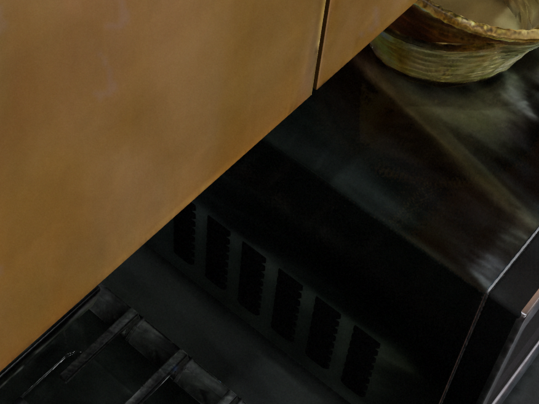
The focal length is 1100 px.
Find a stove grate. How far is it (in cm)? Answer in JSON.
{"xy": [111, 305], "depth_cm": 99.8}
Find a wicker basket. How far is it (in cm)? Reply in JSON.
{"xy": [415, 54], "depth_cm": 85.3}
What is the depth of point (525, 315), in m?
0.771
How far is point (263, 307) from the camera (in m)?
1.028
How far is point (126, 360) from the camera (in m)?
1.001
